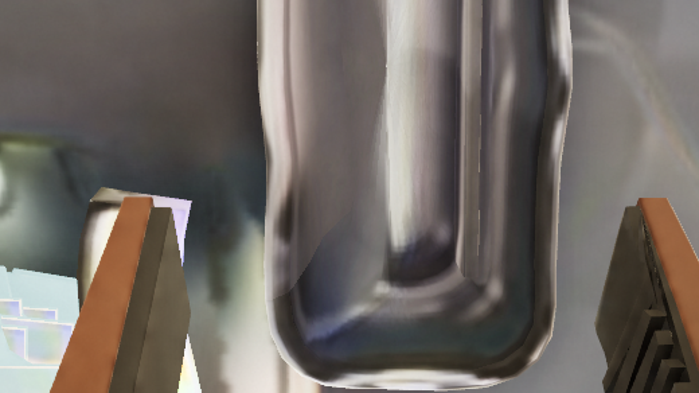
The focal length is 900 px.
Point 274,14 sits 15.1cm from the camera.
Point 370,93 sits 18.0cm from the camera.
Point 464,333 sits 17.6cm from the camera.
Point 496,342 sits 17.2cm from the camera.
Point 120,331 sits 11.6cm from the camera.
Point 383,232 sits 18.8cm from the camera.
